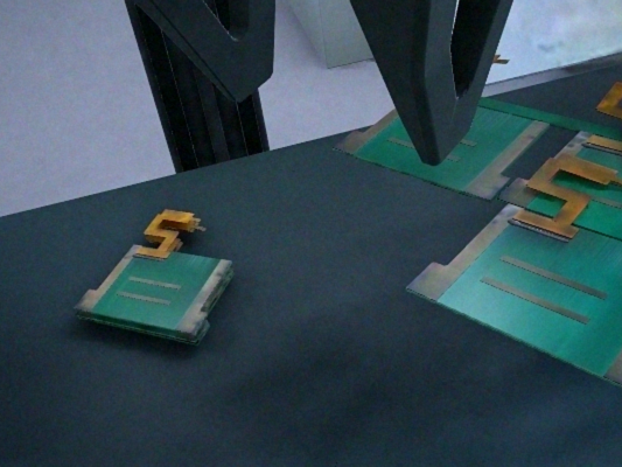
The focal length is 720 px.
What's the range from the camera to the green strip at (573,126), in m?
0.203 meters
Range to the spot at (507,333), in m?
0.147 meters
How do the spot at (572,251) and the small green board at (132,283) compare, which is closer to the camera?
the spot at (572,251)
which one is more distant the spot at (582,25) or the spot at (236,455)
the spot at (582,25)
